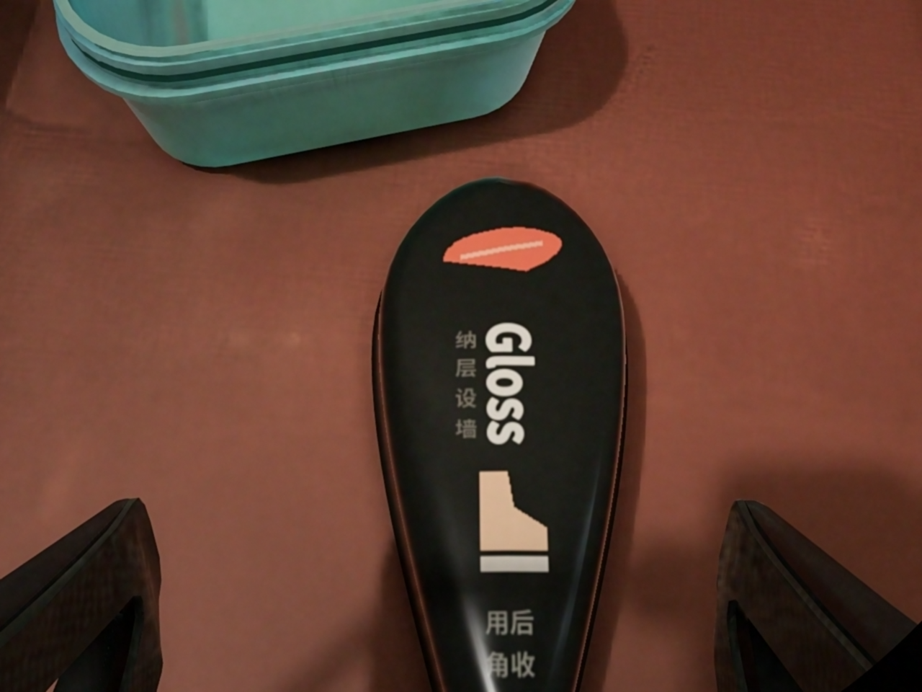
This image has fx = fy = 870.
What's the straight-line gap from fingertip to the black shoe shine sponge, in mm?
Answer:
About 56 mm
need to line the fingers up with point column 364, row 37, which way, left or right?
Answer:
Left
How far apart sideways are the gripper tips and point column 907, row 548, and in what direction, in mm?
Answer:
102 mm right
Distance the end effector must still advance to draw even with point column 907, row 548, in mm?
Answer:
About 57 mm
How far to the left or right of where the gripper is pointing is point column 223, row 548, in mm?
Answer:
49 mm left
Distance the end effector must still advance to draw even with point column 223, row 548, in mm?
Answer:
About 57 mm
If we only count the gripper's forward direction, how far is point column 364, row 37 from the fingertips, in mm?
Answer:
About 105 mm
